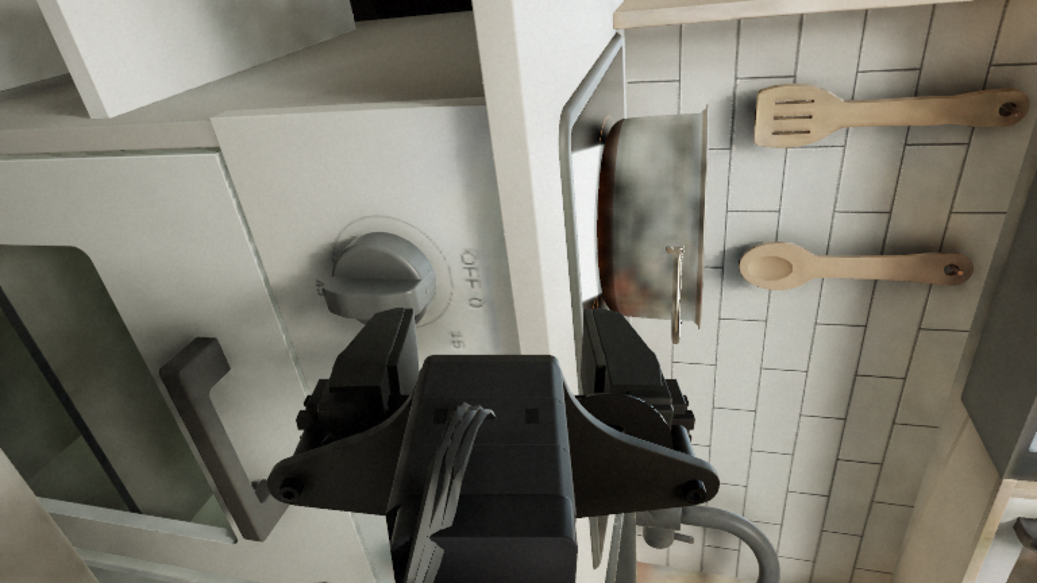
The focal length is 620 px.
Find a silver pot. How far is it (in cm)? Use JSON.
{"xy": [669, 176], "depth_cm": 29.3}
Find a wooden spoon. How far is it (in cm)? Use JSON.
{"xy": [770, 262], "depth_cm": 46.5}
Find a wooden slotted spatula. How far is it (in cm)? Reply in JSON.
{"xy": [806, 130], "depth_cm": 40.6}
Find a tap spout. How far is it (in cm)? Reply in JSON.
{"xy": [770, 556], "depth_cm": 58.9}
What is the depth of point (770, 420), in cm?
56.3
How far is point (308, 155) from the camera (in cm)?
23.1
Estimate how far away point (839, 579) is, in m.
0.645
